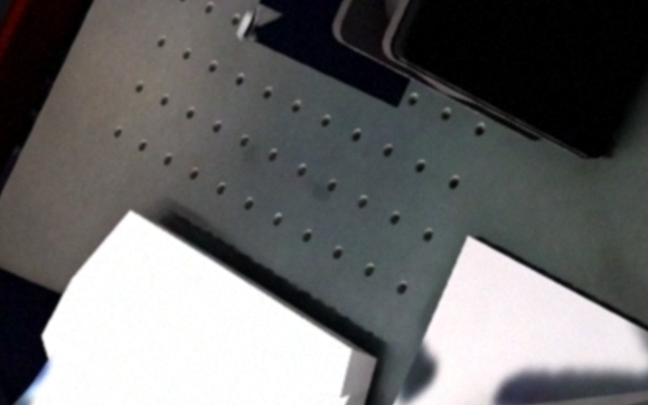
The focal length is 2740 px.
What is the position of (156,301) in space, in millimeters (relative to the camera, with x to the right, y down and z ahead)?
(-78, 46, 1267)

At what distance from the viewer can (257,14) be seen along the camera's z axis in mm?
1312

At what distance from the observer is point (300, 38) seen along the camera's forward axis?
1.280 meters

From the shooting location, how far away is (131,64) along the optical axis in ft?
4.519

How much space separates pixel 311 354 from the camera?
1.170 meters

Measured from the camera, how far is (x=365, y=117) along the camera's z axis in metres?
1.226

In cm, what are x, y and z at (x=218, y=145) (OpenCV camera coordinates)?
(-5.0, -2.7, 130.0)

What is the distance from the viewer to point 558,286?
1093 mm

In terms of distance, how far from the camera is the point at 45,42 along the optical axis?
5.175 ft

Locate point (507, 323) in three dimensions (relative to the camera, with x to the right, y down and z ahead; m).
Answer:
(0.074, 0.049, 1.107)

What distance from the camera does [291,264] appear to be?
1229 mm

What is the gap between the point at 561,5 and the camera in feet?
3.514
